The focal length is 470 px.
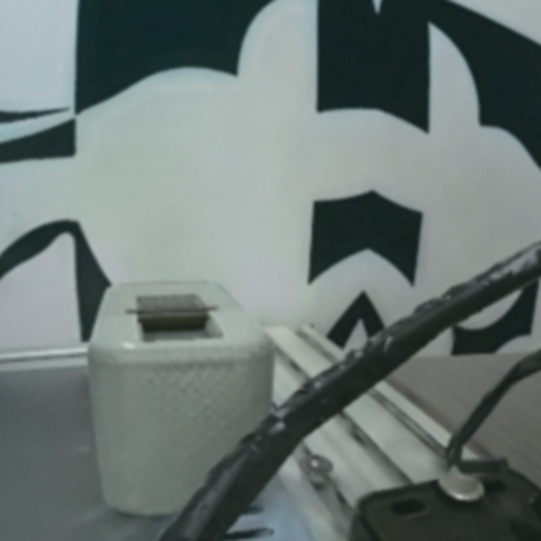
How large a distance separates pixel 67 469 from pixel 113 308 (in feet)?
0.20

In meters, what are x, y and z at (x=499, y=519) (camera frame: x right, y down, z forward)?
(0.071, 0.067, 0.112)

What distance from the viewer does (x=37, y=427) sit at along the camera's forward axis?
0.552 feet

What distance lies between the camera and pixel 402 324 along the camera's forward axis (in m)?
0.13

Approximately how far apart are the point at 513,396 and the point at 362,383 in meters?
0.17

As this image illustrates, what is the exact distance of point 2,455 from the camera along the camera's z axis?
0.14 m

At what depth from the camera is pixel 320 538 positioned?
4.73 inches

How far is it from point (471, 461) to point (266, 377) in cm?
6.7

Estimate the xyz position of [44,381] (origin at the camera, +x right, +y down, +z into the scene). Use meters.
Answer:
(-0.117, 0.054, 0.216)

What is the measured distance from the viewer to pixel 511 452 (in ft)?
0.58

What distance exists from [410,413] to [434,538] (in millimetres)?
109

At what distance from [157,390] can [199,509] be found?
3.8 cm

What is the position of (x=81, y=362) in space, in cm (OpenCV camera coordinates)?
(-10.9, 5.0, 24.8)

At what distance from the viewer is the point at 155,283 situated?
20.1 cm

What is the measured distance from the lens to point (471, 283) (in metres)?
0.13

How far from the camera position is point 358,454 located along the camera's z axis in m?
0.17

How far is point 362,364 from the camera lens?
120 millimetres
